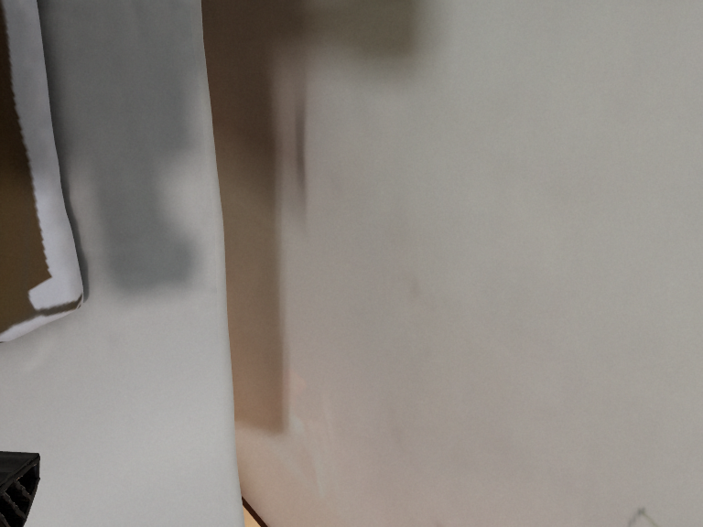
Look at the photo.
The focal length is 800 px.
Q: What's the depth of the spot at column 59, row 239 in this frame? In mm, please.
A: 313 millimeters.
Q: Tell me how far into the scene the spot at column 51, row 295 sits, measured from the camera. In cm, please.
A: 32.0 centimeters.
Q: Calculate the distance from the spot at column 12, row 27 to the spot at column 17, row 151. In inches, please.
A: 1.7 inches.
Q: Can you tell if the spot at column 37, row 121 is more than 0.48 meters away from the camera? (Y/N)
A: N.
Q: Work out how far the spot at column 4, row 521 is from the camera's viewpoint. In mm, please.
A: 154 millimeters.
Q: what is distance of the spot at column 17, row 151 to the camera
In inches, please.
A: 11.5 inches.
